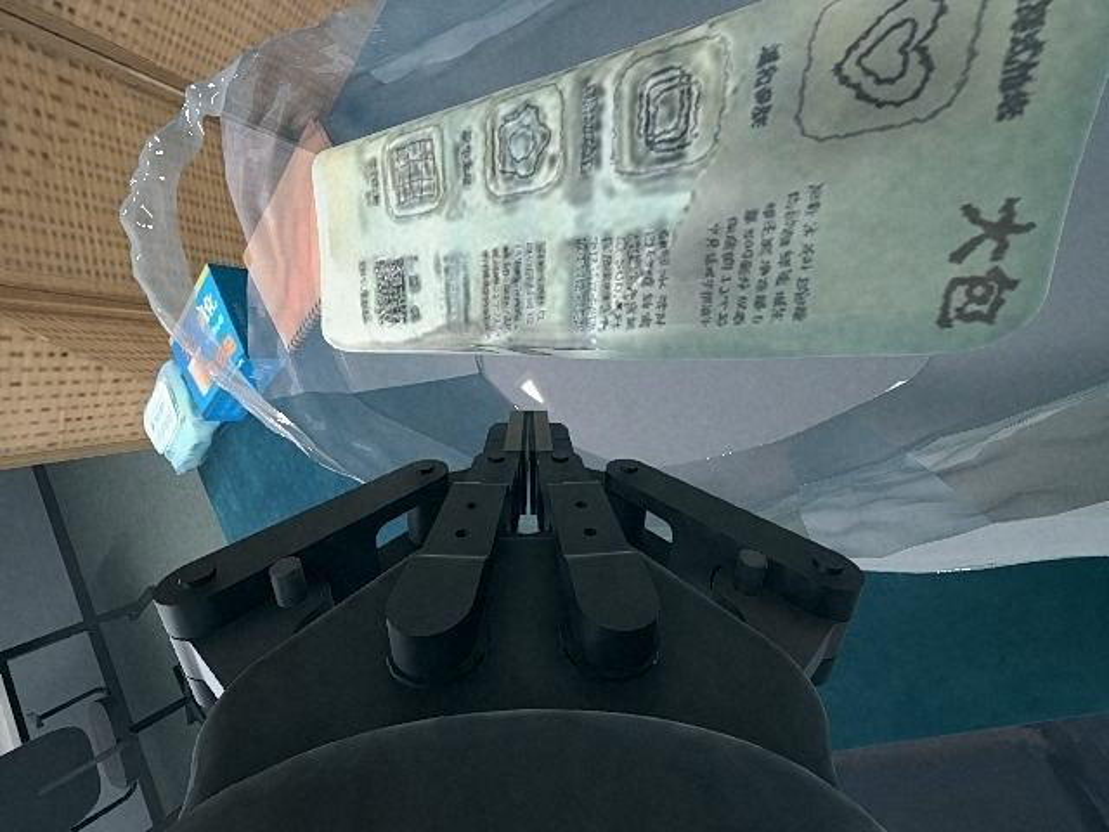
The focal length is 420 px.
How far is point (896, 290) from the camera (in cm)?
10.4
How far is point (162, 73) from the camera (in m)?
0.864
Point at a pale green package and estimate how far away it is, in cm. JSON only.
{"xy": [940, 229], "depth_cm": 9.9}
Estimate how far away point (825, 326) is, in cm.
11.2
